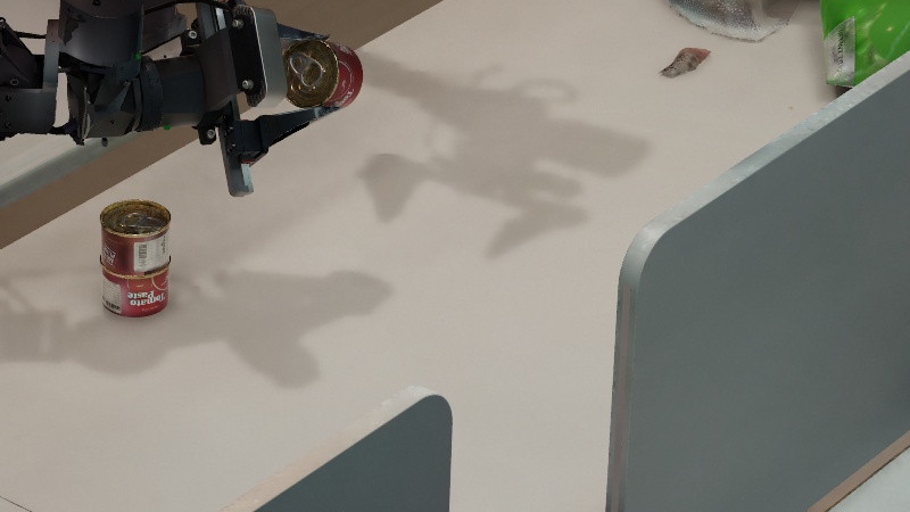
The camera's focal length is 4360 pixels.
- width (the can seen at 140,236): 5 cm
